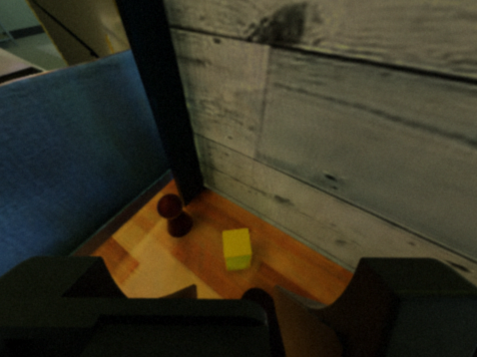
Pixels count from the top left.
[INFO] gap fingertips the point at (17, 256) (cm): 29.9
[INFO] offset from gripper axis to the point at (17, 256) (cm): 28.0 left, then 5.7 down
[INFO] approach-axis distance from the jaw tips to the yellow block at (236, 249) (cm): 5.8
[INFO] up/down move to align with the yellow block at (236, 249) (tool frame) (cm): 1.5 down
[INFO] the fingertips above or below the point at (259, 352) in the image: above
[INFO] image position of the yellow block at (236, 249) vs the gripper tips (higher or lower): higher
